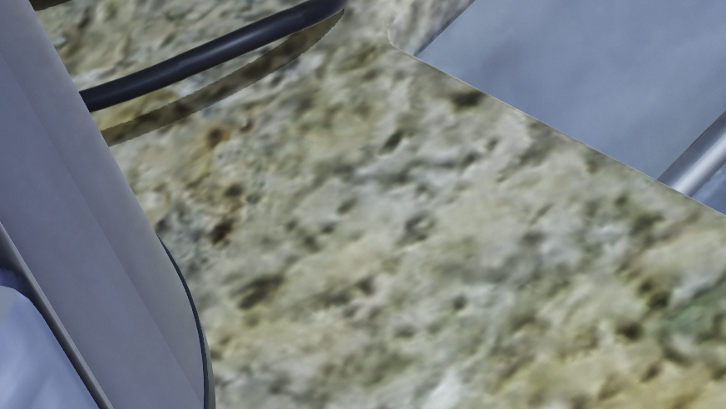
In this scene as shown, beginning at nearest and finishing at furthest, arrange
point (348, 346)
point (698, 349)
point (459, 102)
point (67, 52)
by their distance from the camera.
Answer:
1. point (698, 349)
2. point (348, 346)
3. point (459, 102)
4. point (67, 52)

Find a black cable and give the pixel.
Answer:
(171, 67)

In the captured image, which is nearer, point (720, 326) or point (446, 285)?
point (720, 326)

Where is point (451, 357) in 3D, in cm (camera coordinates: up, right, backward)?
(-3.9, 2.3, -59.8)

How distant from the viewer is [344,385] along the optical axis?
1.980ft

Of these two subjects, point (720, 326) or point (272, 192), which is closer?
point (720, 326)

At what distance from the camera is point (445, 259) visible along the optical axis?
0.621m

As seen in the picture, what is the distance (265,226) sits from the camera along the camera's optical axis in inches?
25.65

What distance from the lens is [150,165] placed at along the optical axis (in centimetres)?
68.4

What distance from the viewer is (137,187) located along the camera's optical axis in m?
0.679

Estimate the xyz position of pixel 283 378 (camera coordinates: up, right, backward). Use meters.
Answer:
(-0.045, -0.021, -0.612)

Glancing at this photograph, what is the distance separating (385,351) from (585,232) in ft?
0.199

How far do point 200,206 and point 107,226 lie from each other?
151 millimetres

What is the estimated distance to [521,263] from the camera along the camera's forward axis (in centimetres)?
61.2

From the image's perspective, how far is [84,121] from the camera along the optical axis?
525 mm

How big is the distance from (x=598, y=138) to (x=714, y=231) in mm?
192

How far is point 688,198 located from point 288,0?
16.2 centimetres

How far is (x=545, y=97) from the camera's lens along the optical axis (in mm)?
761
